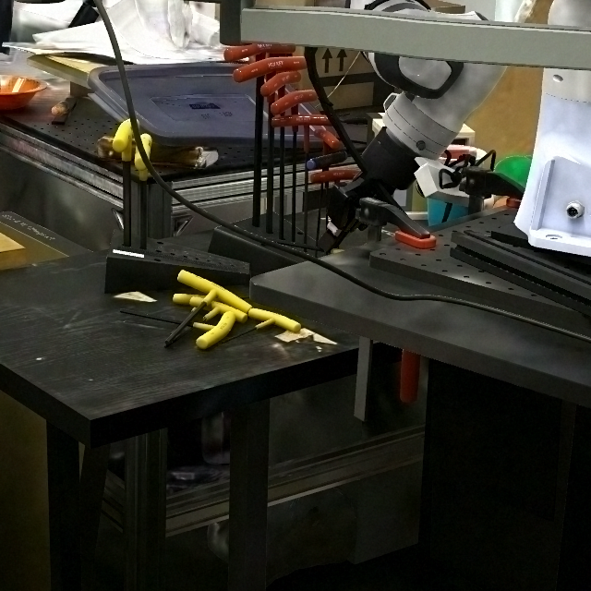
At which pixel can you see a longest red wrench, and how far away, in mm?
[255,222], 2155 mm

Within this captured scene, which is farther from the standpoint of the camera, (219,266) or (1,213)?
(1,213)

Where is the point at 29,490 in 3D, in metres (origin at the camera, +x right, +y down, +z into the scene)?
(-0.433, 0.317, 2.464)

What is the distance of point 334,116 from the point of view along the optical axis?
1.89 m

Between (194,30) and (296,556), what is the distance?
0.95 m

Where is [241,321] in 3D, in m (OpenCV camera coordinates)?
(-0.068, 0.033, 1.900)

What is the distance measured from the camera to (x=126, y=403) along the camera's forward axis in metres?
1.66

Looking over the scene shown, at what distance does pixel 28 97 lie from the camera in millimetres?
2627

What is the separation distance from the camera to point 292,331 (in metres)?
1.88

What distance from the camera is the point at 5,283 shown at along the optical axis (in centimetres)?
201.8

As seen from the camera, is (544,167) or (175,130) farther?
(175,130)

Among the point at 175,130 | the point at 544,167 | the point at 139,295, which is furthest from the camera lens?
the point at 175,130

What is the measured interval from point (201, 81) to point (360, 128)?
0.933 feet

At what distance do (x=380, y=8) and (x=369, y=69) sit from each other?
89.5 centimetres

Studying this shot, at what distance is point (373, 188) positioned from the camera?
1.94 metres

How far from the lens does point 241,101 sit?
2.50 metres

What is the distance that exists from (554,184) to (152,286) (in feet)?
2.28

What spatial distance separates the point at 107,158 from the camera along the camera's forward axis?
7.590ft
